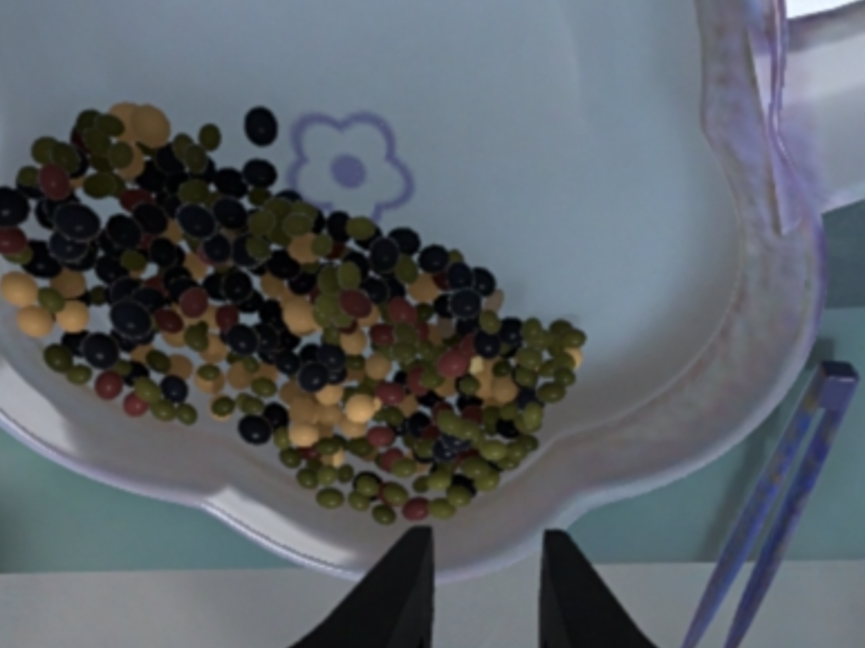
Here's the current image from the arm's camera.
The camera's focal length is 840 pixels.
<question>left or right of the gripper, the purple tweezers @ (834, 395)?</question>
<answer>right</answer>
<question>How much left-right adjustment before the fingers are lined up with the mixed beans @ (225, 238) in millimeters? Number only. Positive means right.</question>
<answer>-44</answer>
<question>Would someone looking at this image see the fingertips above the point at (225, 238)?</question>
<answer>no</answer>
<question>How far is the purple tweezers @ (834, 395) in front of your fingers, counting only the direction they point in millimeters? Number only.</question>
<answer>61</answer>
